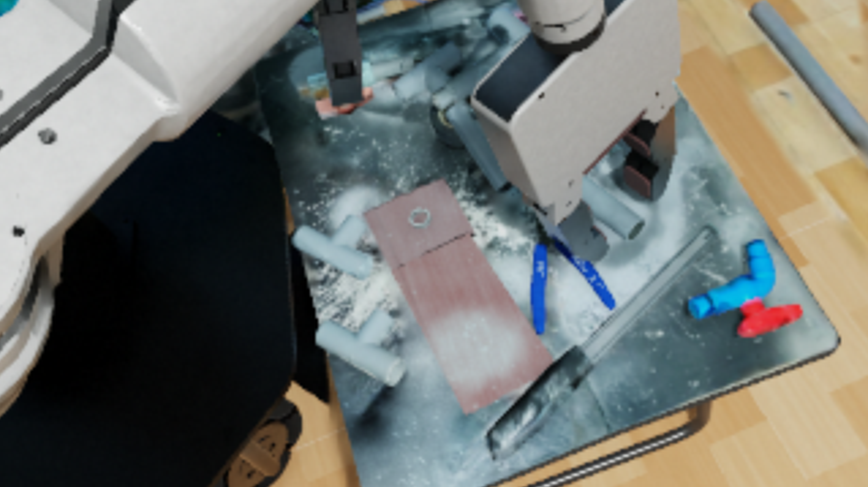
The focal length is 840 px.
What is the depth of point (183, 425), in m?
0.819
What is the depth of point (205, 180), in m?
0.967
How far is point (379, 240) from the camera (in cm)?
83.6
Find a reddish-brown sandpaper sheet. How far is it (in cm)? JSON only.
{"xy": [480, 325], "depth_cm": 76.9}
